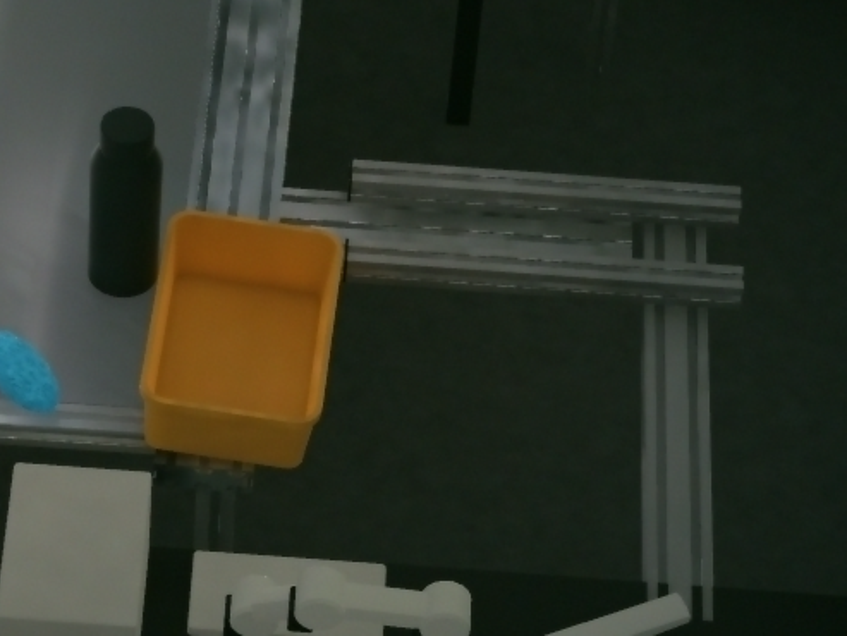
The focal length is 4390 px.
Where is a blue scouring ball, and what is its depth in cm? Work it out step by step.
Location: (7, 349)
Edges: (0, 391), (40, 355)
Size in the image = √((40 − 0)² + (391 − 355)²) = 54 px
True size ≈ 4.9 cm
Depth = focal length × true size / size in the image = 4390 × 4.9 / 54 = 398.4 cm
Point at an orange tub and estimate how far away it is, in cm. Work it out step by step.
Location: (249, 387)
Edges: (149, 325), (329, 352)
Size in the image = √((329 − 149)² + (352 − 325)²) = 182 px
True size ≈ 16.4 cm
Depth = focal length × true size / size in the image = 4390 × 16.4 / 182 = 395.6 cm
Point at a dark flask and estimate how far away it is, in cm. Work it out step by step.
Location: (119, 177)
Edges: (89, 201), (161, 202)
Size in the image = √((161 − 89)² + (202 − 201)²) = 72 px
True size ≈ 6.6 cm
Depth = focal length × true size / size in the image = 4390 × 6.6 / 72 = 402.4 cm
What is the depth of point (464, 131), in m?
5.385
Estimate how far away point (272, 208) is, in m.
4.194
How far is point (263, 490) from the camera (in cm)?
496.8
